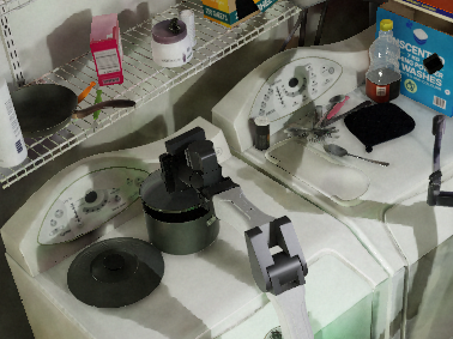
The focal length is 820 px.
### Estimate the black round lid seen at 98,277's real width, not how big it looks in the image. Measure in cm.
about 24 cm

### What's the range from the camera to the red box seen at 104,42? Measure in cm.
about 201 cm

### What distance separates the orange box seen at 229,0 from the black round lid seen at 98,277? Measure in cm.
about 81 cm

